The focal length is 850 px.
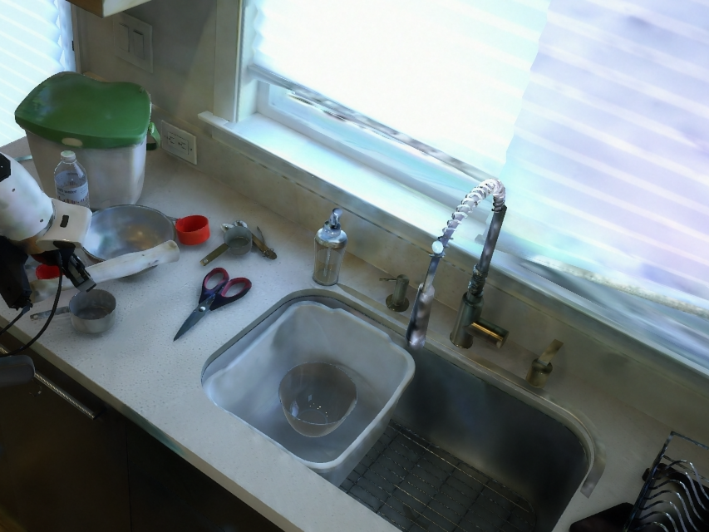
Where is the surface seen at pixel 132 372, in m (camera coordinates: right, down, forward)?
(-0.405, 0.195, 1.547)

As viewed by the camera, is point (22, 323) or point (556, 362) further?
point (556, 362)

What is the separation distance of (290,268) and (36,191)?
2.288ft

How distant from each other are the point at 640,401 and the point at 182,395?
0.865m

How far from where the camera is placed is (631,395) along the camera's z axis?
1640mm

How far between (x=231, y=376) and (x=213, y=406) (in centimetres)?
15.0

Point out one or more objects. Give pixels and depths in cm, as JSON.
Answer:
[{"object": "black dish rack", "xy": [659, 499], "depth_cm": 144.5}, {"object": "whitish rolling pin", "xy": [108, 268], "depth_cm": 148.0}, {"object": "red measuring cup", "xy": [185, 226], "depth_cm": 186.9}, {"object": "steel measuring cup", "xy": [86, 307], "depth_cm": 165.3}, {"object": "glass bowl", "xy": [300, 387], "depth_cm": 181.3}, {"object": "glass soap bottle", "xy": [333, 254], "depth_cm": 173.9}]

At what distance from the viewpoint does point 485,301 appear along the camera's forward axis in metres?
1.738

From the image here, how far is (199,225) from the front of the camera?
1.875 m

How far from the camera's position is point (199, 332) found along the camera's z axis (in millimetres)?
1649

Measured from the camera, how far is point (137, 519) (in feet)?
5.731

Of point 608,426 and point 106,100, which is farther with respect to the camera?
point 106,100

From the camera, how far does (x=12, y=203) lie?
3.879 feet

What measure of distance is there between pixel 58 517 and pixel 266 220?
2.813ft

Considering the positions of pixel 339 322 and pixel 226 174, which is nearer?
pixel 339 322

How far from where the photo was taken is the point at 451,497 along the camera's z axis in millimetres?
1699

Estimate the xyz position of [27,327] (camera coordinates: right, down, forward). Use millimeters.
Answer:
(-618, 115, 1598)

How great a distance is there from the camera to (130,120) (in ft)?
5.838
